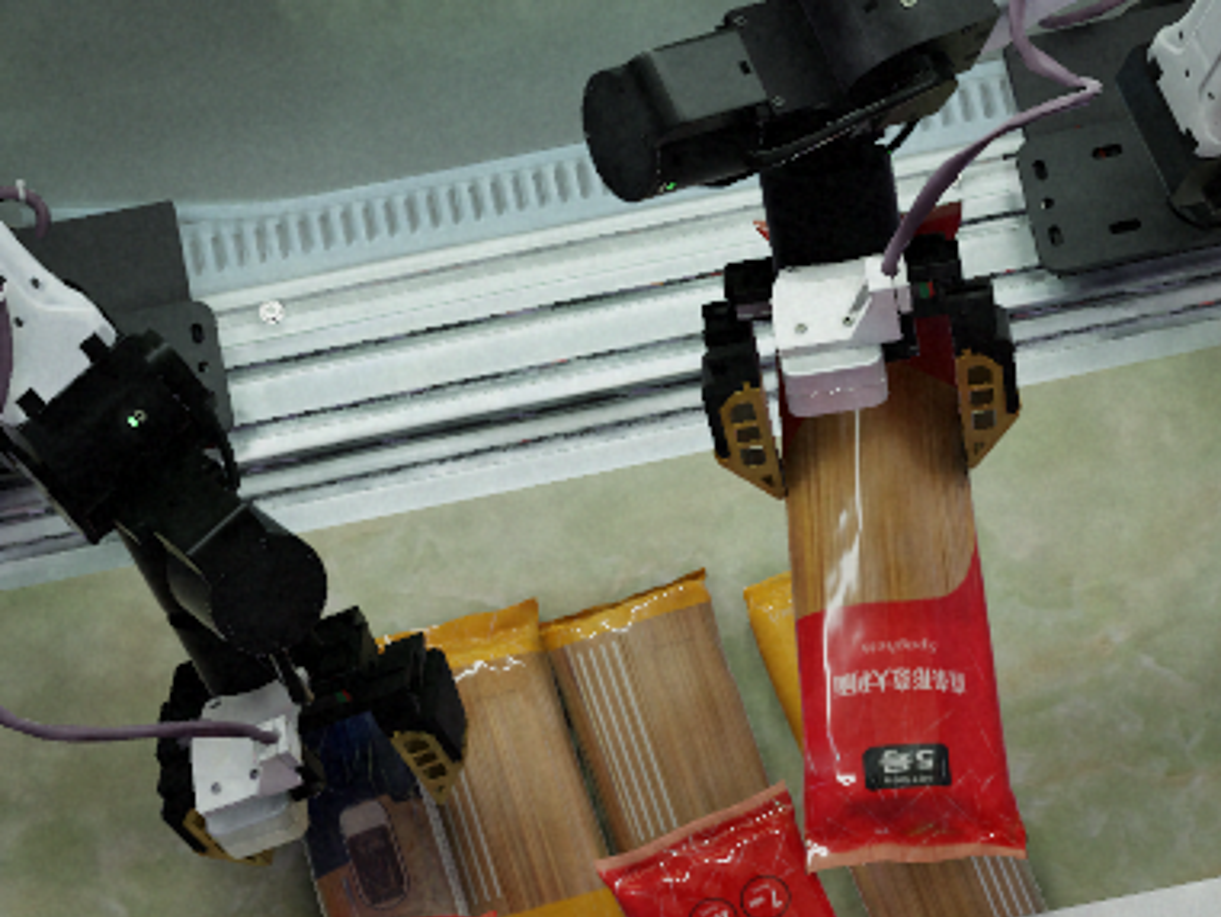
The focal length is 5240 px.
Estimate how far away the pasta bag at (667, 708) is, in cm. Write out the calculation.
Physical size: about 8.2 cm
Endpoints: (576, 739), (736, 686)
Apparent size = sqrt((736 - 576)^2 + (739 - 686)^2) = 169 px
Depth = focal length * physical size / apparent size = 5240 * 8.2 / 169 = 254.2 cm
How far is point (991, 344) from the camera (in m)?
2.217
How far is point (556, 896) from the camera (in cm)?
253.9
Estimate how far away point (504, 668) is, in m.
2.566
